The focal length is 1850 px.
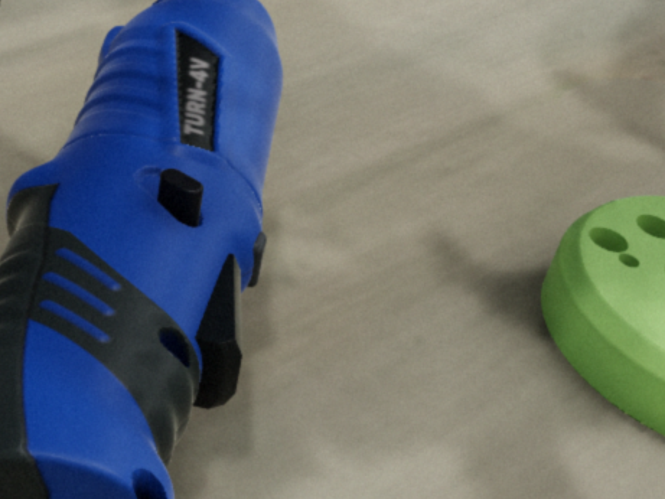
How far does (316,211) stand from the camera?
48.8cm

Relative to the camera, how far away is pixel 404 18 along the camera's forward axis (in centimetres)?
59.8

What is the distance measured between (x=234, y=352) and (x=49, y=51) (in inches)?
6.63

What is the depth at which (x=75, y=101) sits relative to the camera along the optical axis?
0.499 m

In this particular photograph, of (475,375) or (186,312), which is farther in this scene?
(475,375)

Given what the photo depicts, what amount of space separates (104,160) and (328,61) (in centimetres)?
16.4

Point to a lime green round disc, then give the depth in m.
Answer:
(664,244), 0.485 m

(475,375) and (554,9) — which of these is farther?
(554,9)

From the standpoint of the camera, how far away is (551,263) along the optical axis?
484 mm

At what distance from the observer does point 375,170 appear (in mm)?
514

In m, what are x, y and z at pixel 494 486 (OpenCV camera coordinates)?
(0.036, 0.053, 0.416)

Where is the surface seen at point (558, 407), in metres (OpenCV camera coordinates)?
(0.054, 0.038, 0.448)

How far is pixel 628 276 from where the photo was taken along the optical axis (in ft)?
1.533

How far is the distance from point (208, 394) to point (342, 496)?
0.128ft

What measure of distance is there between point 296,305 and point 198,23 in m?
0.075

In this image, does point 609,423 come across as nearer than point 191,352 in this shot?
No

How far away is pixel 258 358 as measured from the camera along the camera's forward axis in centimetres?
43.0

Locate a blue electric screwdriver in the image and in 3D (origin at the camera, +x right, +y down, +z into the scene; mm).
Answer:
[74,326], at (-50, 15, 360)

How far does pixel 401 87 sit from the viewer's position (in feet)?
1.831
